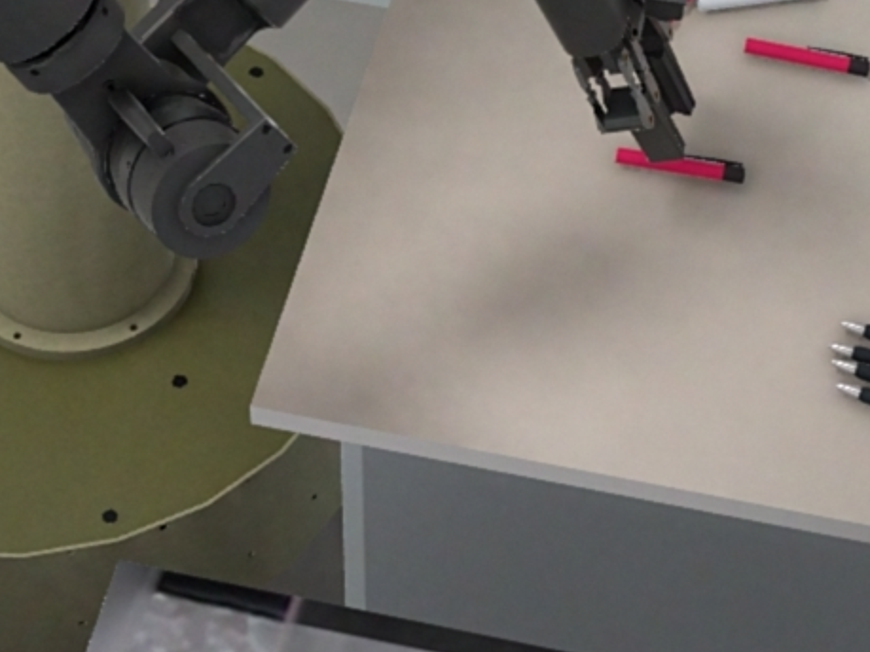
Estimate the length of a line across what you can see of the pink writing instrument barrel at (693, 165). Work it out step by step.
True span ≈ 8.2 cm
Edges: (616, 152), (744, 174)
Span in pixels = √((744 − 616)² + (174 − 152)²) = 130 px
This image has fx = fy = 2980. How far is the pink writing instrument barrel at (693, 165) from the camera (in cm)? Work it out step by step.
Depth = focal length × true span ÷ span in pixels = 2980 × 8.2 ÷ 130 = 188.0 cm
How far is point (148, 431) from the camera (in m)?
2.237
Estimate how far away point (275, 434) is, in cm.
223.5
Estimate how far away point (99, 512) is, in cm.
219.3
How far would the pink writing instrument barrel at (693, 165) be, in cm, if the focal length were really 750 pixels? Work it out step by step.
Depth = focal length × true span ÷ span in pixels = 750 × 8.2 ÷ 130 = 47.3 cm
